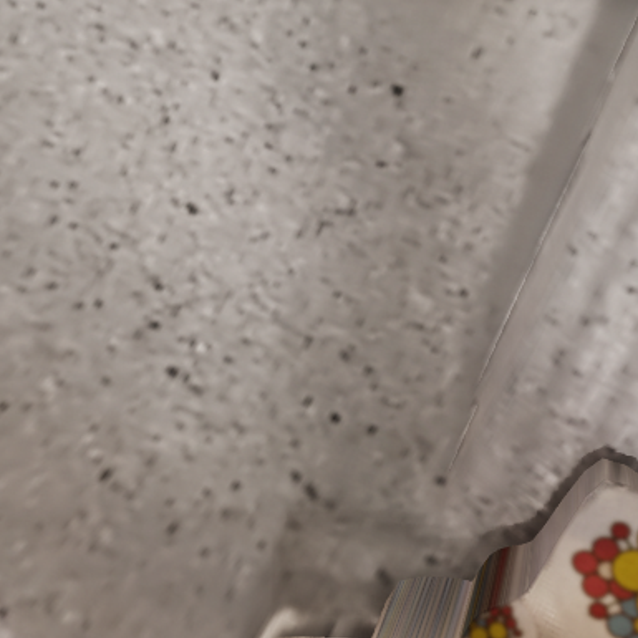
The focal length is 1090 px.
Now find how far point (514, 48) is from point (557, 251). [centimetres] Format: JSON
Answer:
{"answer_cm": 7.9}
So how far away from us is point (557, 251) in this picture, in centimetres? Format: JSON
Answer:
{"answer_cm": 33.1}
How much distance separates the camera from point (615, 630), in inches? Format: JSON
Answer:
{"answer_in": 10.9}
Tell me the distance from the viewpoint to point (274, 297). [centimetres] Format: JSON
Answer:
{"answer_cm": 36.7}
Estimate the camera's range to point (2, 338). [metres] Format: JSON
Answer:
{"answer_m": 0.323}
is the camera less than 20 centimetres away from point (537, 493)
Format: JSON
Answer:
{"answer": false}
